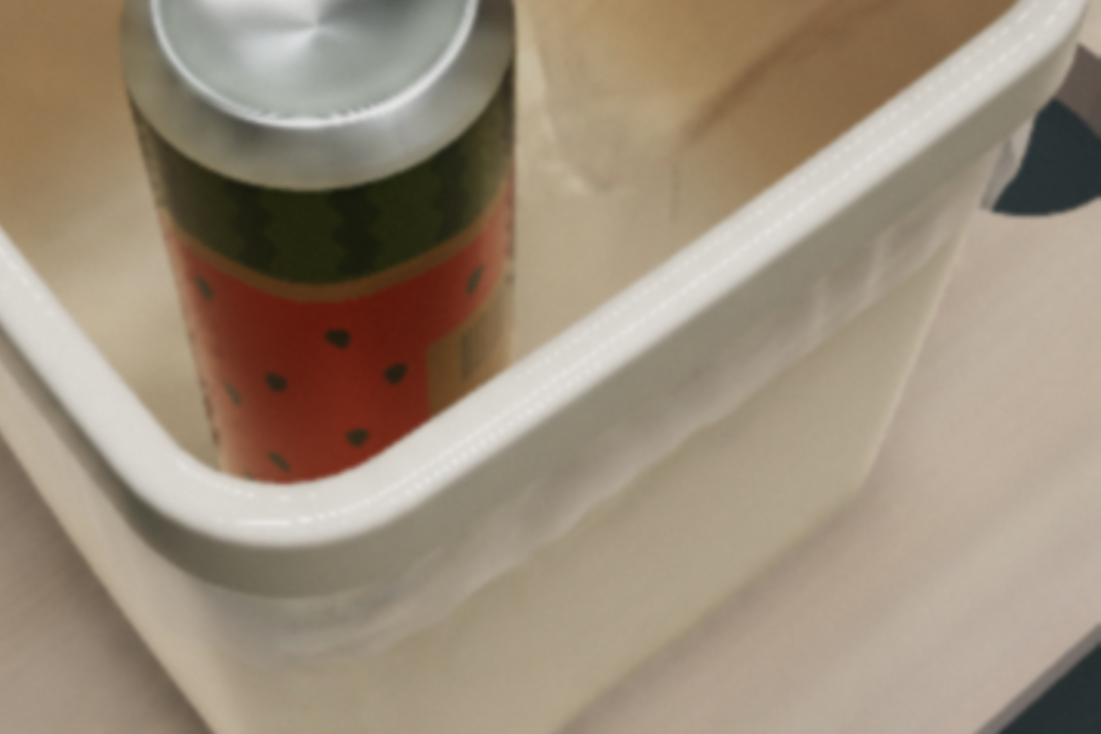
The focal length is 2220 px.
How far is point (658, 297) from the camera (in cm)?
27.6
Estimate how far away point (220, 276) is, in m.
0.327
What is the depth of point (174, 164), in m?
0.308
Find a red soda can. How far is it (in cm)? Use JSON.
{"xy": [377, 7], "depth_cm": 31.3}
